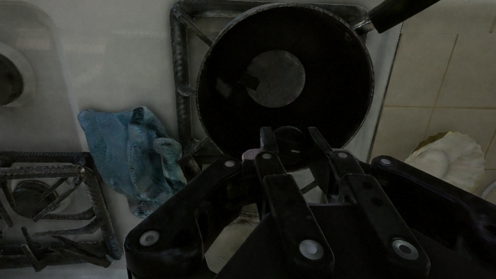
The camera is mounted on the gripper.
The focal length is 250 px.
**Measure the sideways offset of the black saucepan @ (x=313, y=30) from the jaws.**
6.0 cm right

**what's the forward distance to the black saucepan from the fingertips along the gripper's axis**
~17.0 cm

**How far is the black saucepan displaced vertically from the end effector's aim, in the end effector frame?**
6.6 cm up

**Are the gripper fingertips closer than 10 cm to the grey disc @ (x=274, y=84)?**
no

